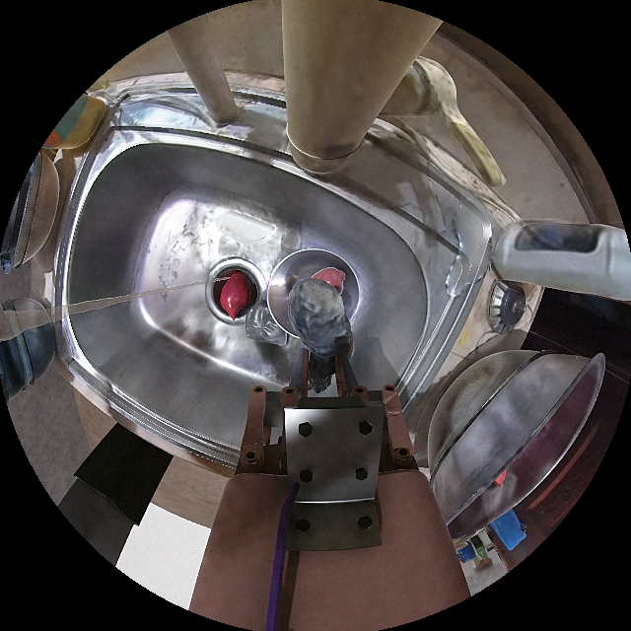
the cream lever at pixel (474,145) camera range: 7.0 cm
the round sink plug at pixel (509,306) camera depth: 18.7 cm
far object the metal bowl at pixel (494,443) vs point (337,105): the metal bowl at pixel (494,443)
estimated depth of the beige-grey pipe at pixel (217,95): 9.8 cm
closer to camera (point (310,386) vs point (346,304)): point (346,304)
